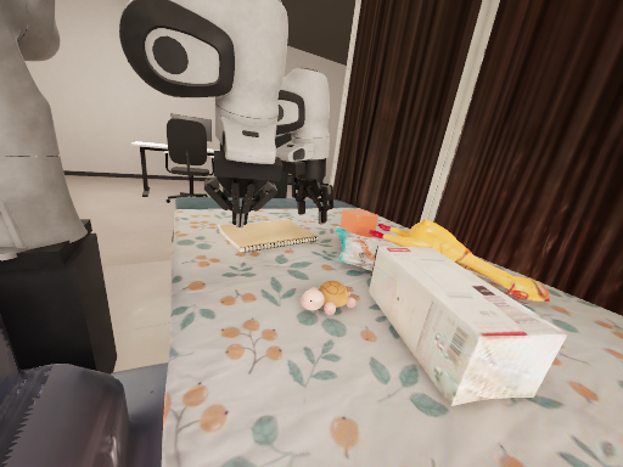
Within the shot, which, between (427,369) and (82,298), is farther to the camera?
(82,298)

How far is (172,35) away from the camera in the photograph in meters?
0.243

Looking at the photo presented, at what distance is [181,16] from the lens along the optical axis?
0.242 meters

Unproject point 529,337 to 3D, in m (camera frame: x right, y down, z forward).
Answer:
(0.196, 0.093, 0.222)

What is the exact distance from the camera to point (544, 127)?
0.620 meters

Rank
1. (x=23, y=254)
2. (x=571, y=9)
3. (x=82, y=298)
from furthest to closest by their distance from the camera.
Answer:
(x=571, y=9), (x=82, y=298), (x=23, y=254)

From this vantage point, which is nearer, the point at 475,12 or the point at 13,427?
the point at 13,427

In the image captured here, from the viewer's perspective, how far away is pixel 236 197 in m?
0.431

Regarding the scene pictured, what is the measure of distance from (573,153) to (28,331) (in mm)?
1157

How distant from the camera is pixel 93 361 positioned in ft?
1.553

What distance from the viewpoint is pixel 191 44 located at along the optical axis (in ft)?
0.824

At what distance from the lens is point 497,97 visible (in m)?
0.703

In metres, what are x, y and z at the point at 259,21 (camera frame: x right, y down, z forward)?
(-0.056, -0.228, 0.266)

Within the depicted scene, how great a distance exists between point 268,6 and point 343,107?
38.04 inches

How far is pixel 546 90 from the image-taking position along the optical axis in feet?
1.999

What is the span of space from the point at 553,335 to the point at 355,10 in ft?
4.269

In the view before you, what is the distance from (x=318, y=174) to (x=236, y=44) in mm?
335
